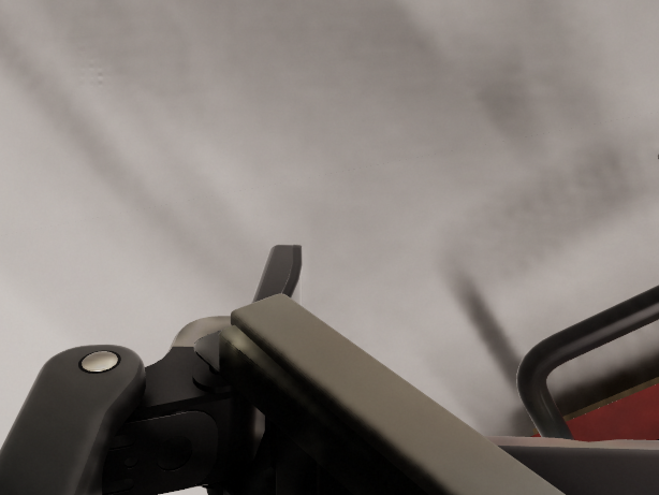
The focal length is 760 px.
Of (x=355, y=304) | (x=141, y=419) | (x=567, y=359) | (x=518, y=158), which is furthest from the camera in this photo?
(x=355, y=304)

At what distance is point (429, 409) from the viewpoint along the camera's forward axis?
85 mm

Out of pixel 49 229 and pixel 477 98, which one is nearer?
pixel 477 98

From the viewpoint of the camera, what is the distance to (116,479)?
0.362 feet

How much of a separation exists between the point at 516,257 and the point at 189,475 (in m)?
0.156

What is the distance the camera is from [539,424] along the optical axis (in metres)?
0.211

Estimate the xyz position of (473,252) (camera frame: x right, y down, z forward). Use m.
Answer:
(0.047, 0.002, 0.242)

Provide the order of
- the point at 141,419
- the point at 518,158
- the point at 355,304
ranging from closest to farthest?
the point at 141,419
the point at 518,158
the point at 355,304

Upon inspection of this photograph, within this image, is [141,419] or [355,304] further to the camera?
[355,304]

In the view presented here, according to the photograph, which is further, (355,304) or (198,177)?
(355,304)

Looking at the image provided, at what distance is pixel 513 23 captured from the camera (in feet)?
0.672

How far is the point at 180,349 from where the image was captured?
122 mm

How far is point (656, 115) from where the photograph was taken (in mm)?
219

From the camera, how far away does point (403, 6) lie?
0.665 feet

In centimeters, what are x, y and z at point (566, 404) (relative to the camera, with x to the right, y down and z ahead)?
(8.7, 5.7, 27.5)

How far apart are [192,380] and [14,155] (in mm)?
139

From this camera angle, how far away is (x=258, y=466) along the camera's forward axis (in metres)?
0.120

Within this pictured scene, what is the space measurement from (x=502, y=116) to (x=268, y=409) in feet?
0.480

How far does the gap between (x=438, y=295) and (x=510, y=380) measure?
4.6cm

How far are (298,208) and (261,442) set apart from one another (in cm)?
11.7

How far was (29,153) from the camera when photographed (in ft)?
0.733

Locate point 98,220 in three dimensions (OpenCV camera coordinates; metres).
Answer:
(-0.071, -0.008, 0.235)

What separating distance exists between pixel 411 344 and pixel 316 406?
0.567 feet
